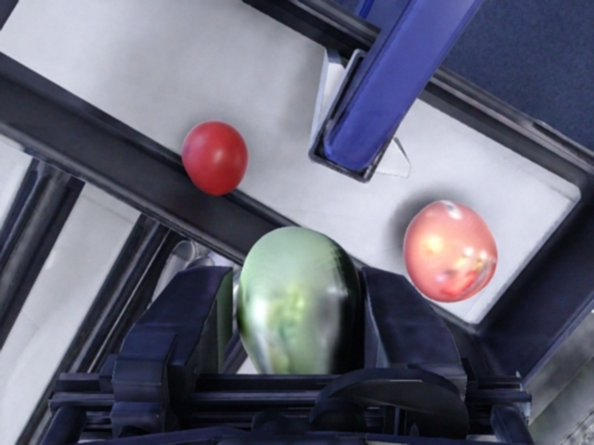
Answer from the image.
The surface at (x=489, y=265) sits 27.5 centimeters from the camera.
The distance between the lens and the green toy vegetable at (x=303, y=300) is 15.3 centimeters.
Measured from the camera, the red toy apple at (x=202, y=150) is 26.6 centimeters away.
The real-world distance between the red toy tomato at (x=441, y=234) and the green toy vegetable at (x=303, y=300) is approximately 13.7 centimeters.
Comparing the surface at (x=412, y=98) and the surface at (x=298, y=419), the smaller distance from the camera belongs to the surface at (x=298, y=419).
